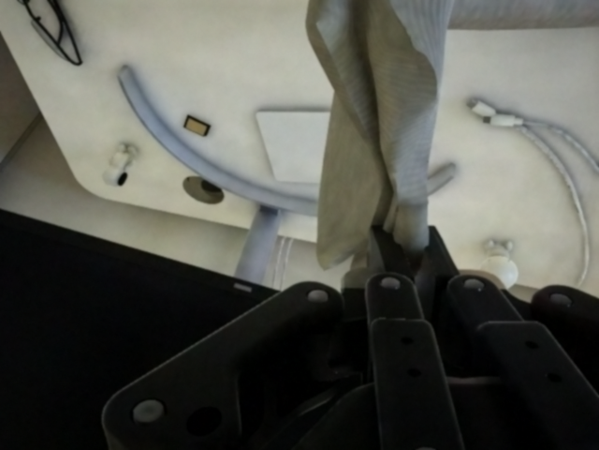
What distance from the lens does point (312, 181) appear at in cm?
67.1

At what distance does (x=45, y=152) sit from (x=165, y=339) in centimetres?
61.7

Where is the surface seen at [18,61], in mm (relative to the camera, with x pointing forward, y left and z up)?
(638, 351, 204)

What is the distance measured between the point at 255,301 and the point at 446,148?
0.911 ft

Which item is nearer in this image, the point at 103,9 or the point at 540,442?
the point at 540,442

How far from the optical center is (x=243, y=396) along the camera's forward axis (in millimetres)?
111

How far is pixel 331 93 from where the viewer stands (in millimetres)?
562

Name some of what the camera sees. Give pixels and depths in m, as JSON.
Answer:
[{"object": "folded black spectacles", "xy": [62, 54], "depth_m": 0.583}, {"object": "desk toy", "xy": [114, 177], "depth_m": 0.684}, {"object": "white cable", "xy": [561, 167], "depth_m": 0.557}, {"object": "memory card", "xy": [191, 125], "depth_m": 0.650}]

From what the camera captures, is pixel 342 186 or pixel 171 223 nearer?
pixel 342 186

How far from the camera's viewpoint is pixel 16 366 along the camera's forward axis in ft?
1.516

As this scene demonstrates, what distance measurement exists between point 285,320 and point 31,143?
3.289ft

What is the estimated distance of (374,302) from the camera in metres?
0.116

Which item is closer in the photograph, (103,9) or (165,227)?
(103,9)

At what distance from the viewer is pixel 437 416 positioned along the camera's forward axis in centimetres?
7.8

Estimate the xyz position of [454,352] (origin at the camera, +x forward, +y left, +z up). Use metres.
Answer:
(0.127, -0.039, -0.032)

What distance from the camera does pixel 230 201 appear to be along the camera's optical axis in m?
0.769

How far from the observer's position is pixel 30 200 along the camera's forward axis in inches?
34.78
